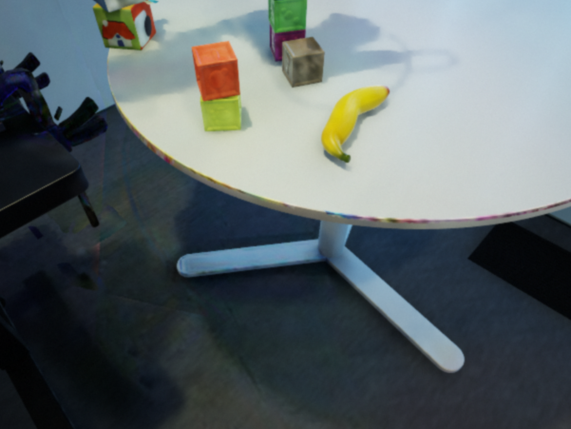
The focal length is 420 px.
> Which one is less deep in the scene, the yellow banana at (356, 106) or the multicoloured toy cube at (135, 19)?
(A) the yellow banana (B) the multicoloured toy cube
(A)
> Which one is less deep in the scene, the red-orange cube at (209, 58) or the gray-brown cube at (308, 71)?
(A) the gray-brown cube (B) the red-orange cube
(B)
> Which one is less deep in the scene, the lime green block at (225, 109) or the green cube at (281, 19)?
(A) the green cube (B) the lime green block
(B)
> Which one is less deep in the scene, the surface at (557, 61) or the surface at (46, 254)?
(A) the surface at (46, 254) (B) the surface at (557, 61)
(B)
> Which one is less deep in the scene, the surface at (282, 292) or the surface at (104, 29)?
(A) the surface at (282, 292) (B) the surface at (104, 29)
(B)
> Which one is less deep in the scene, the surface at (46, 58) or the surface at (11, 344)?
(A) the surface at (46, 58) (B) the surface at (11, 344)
(B)
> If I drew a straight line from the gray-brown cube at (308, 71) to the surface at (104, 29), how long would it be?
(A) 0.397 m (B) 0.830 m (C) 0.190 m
(A)
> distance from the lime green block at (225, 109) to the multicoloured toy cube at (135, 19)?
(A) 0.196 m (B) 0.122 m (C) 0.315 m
(C)
